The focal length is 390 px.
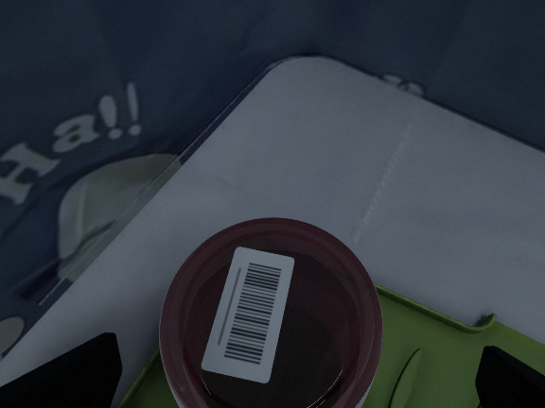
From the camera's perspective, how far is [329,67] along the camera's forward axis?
31.6 centimetres

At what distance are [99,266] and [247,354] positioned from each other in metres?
0.174

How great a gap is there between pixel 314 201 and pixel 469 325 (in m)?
0.118

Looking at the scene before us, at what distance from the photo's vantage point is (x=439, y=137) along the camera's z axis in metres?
0.282

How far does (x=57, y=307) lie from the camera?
0.223 meters

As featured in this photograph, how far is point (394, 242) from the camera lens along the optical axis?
241 millimetres

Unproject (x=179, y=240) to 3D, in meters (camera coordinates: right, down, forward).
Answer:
(-0.057, 0.022, 0.242)

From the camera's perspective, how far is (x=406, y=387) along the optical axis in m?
0.197

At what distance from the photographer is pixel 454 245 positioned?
0.787 ft

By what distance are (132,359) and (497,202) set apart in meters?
0.244

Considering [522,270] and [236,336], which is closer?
[236,336]

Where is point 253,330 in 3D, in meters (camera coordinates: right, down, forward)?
(-0.004, 0.029, 0.091)

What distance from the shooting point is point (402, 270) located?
9.13 inches

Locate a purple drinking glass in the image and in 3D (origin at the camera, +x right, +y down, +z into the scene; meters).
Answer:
[237, 336], at (-0.008, 0.031, 0.090)

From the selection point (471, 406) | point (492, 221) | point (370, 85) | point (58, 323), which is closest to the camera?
point (471, 406)

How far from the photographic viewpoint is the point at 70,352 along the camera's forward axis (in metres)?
0.094

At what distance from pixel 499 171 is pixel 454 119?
0.052 m

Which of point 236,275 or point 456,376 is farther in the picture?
point 456,376
